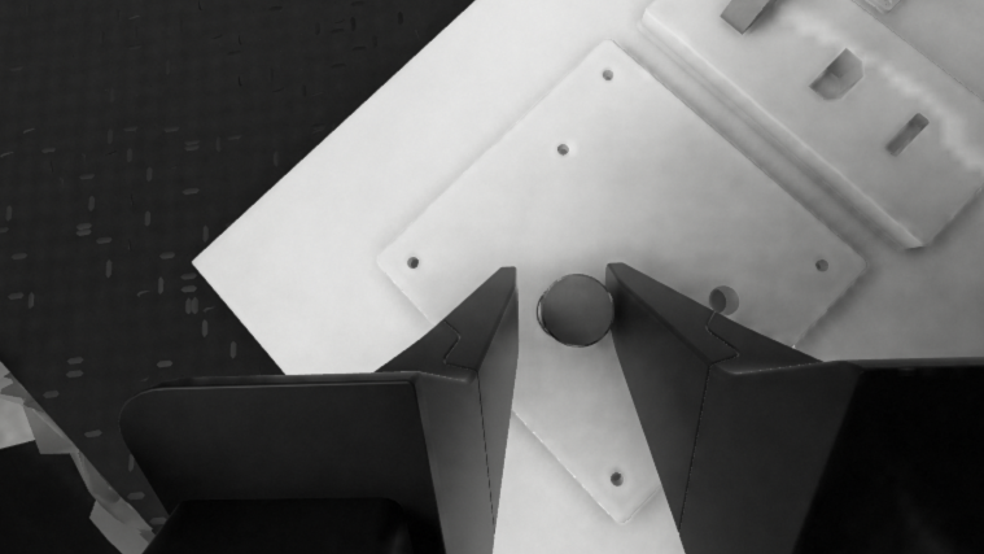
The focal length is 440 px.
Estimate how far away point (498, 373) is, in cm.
7.7
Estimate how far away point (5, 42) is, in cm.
17.7
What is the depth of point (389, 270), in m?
0.141
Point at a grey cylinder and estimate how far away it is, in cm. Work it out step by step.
Location: (587, 321)
Opposite edges: (551, 284), (604, 337)
Span in the image = sqrt((604 - 551)^2 + (337 - 284)^2) = 75 px
True span: about 1.6 cm
Depth = focal length * true span / span in the image = 440 * 1.6 / 75 = 9.4 cm
